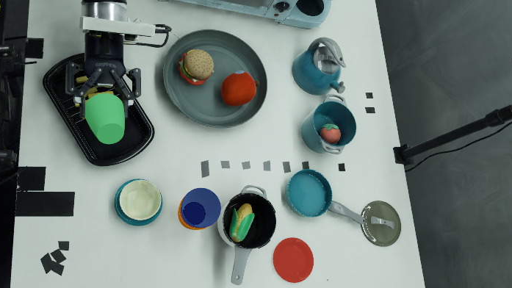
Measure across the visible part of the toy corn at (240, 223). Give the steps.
True span ≈ 8.5 cm
Edge pixels: (236, 242), (246, 203)
Apparent span = sqrt((246 - 236)^2 + (242 - 203)^2) = 40 px
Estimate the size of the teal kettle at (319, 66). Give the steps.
True span ≈ 14.6 cm
Edge pixels: (319, 37), (319, 95)
Apparent span = 95 - 37 = 58 px
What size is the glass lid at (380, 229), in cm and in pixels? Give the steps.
True span ≈ 11.2 cm
Edge pixels: (380, 200), (380, 246)
Apparent span = 246 - 200 = 46 px
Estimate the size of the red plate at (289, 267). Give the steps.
True span ≈ 9.8 cm
Edge pixels: (293, 237), (293, 282)
Apparent span = 282 - 237 = 45 px
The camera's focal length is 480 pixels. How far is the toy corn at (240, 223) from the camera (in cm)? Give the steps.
Distance = focal length * true span / apparent span = 480 * 8.5 / 40 = 102.0 cm
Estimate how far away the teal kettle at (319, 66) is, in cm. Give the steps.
Distance = focal length * true span / apparent span = 480 * 14.6 / 58 = 120.8 cm
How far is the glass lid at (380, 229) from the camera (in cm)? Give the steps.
Distance = focal length * true span / apparent span = 480 * 11.2 / 46 = 116.9 cm
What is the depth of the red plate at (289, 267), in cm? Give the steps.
Distance = focal length * true span / apparent span = 480 * 9.8 / 45 = 104.5 cm
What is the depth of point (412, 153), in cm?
121.5
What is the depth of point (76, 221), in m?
0.959
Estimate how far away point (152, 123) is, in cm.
107.0
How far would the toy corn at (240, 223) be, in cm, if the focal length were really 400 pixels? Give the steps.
Distance = focal length * true span / apparent span = 400 * 8.5 / 40 = 85.0 cm
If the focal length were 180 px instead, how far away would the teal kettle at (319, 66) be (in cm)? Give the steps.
Distance = focal length * true span / apparent span = 180 * 14.6 / 58 = 45.3 cm
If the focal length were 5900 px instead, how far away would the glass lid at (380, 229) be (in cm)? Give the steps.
Distance = focal length * true span / apparent span = 5900 * 11.2 / 46 = 1436.5 cm
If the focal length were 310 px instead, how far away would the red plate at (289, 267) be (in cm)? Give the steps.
Distance = focal length * true span / apparent span = 310 * 9.8 / 45 = 67.5 cm
